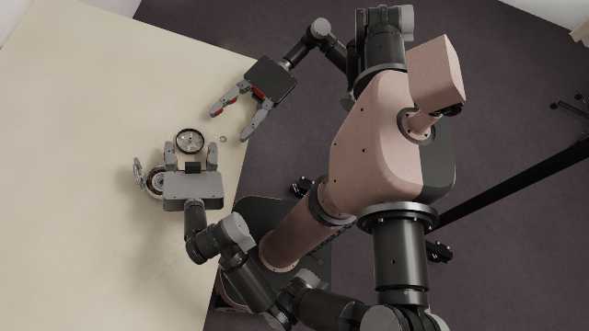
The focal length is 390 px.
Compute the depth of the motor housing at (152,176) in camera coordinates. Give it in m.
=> 1.11m
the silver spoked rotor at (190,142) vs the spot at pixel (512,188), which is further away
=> The spot at pixel (512,188)
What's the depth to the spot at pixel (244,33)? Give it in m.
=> 2.54m
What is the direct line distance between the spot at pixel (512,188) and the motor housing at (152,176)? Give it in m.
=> 1.27m
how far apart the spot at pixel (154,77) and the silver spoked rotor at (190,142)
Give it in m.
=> 0.27m
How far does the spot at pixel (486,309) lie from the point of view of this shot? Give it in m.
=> 2.19m
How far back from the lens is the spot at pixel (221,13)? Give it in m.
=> 2.56m
